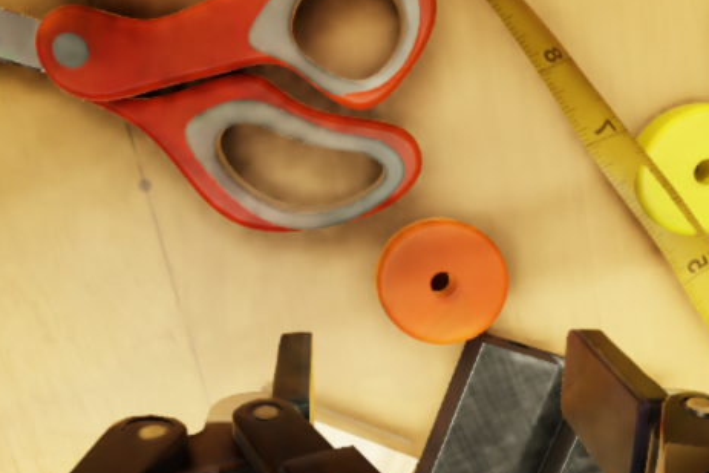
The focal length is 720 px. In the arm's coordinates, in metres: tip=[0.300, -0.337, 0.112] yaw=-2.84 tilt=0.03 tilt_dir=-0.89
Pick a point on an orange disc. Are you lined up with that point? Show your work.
Orange disc: pixel (400, 290)
Going straight down, the gripper lands at: (411, 305)
Gap right in the picture ≈ -0.003 m
Gap up in the picture ≈ 0.005 m
Picture right, in the arm's axes = (cos(yaw), sin(yaw)) = (cos(-2.84), sin(-2.84)) = (-0.955, -0.297)
Picture up, in the arm's axes = (-sin(yaw), cos(yaw)) = (0.297, -0.955)
Move = gap right × picture right + gap up × picture up = -0.003 × (-0.955, -0.297) + 0.005 × (0.297, -0.955) = (0.004, -0.004) m
New position = tip + move = (0.300, -0.337) + (0.004, -0.004) = (0.304, -0.341) m
Distance to move = √(0.004² + (-0.004)²) = 0.006 m
Lined up (within 0.02 m)? 0.006 < 0.02, so yes
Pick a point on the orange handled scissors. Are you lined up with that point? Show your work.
Orange handled scissors: pixel (189, 132)
Going straight down, the gripper lands at: (411, 305)
Gap right in the picture ≈ -0.061 m
Gap up in the picture ≈ 0.052 m
Picture right, in the arm's axes = (cos(yaw), sin(yaw)) = (cos(-2.84), sin(-2.84)) = (-0.955, -0.297)
Picture up, in the arm's axes = (-sin(yaw), cos(yaw)) = (0.297, -0.955)
Move = gap right × picture right + gap up × picture up = -0.061 × (-0.955, -0.297) + 0.052 × (0.297, -0.955) = (0.074, -0.032) m
New position = tip + move = (0.300, -0.337) + (0.074, -0.032) = (0.374, -0.369) m
Distance to move = √(0.074² + (-0.032)²) = 0.081 m
Lined up (within 0.02 m)? 0.081 ≥ 0.02, so no
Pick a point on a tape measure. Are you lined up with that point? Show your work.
Tape measure: pixel (571, 97)
Going straight down, the gripper lands at: (411, 305)
Gap right in the picture ≈ 0.044 m
Gap up in the picture ≈ 0.058 m
Picture right, in the arm's axes = (cos(yaw), sin(yaw)) = (cos(-2.84), sin(-2.84)) = (-0.955, -0.297)
Picture up, in the arm's axes = (-sin(yaw), cos(yaw)) = (0.297, -0.955)
Move = gap right × picture right + gap up × picture up = 0.044 × (-0.955, -0.297) + 0.058 × (0.297, -0.955) = (-0.025, -0.068) m
New position = tip + move = (0.300, -0.337) + (-0.025, -0.068) = (0.275, -0.405) m
Distance to move = √((-0.025)² + (-0.068)²) = 0.072 m
Lined up (within 0.02 m)? 0.072 ≥ 0.02, so no
